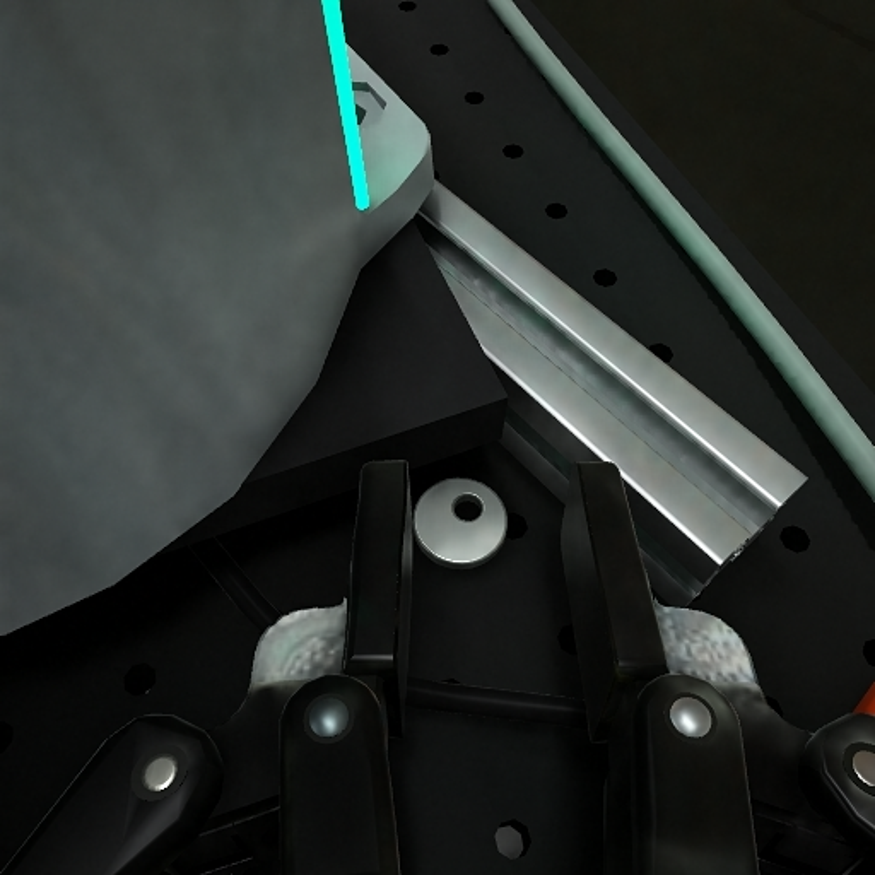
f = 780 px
measured fingertip distance to the metal washer: 25 millimetres
fingertips → the surface at (499, 255): 57 millimetres
the surface at (828, 142) from gripper fingertips: 184 millimetres
the surface at (778, 23) camera range: 270 millimetres
the surface at (778, 23) side-to-side offset from the fingertips: right 110 millimetres
